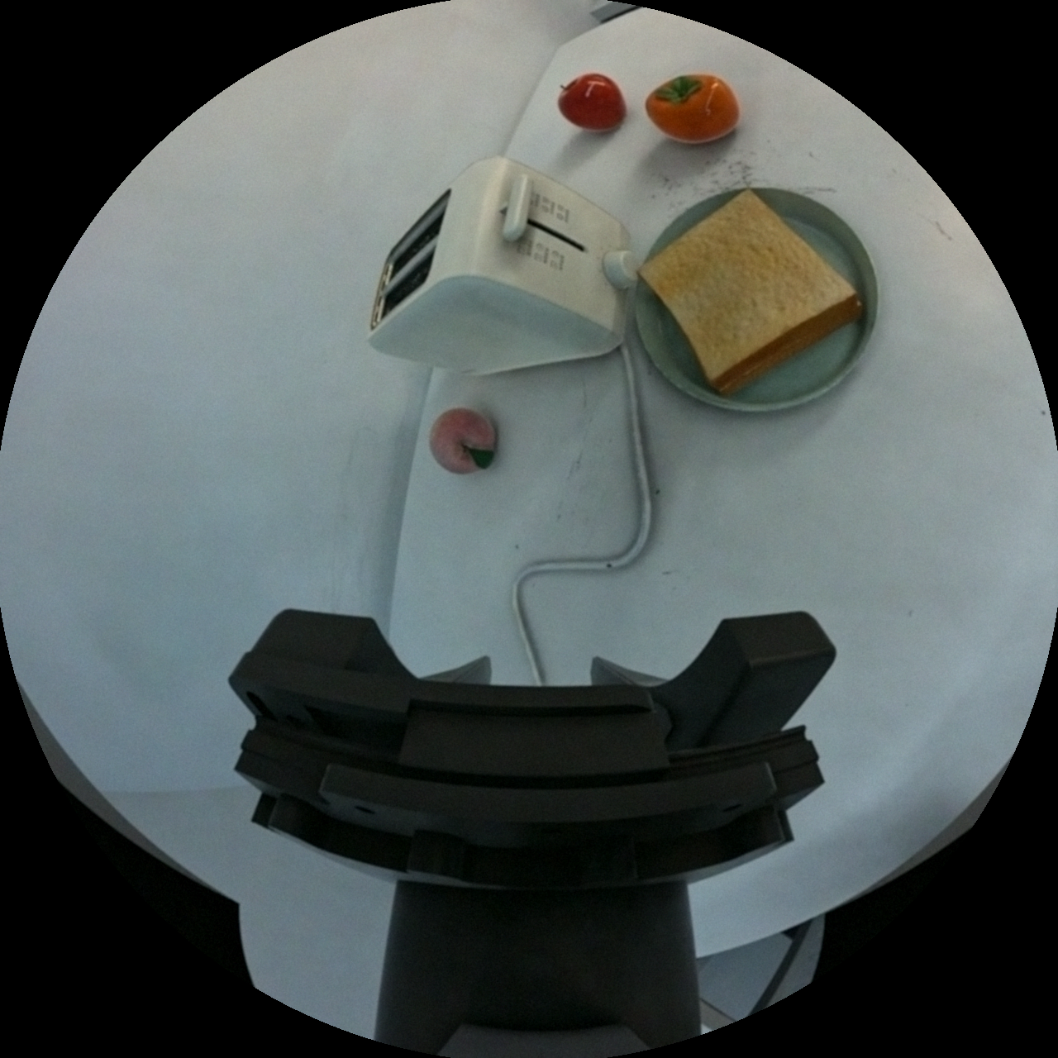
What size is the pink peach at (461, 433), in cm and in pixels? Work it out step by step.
Actual span ≈ 7.5 cm
Endpoints: (461, 407), (461, 474)
Span in the image = 474 - 407 = 67 px
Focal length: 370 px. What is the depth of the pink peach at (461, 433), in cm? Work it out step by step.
Distance = focal length × actual span / span in the image = 370 × 7.5 / 67 = 41.4 cm
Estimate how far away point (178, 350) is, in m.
0.299
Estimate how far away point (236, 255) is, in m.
0.289
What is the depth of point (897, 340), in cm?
11.8
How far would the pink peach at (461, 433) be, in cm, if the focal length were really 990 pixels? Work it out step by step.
Distance = focal length × actual span / span in the image = 990 × 7.5 / 67 = 110.8 cm
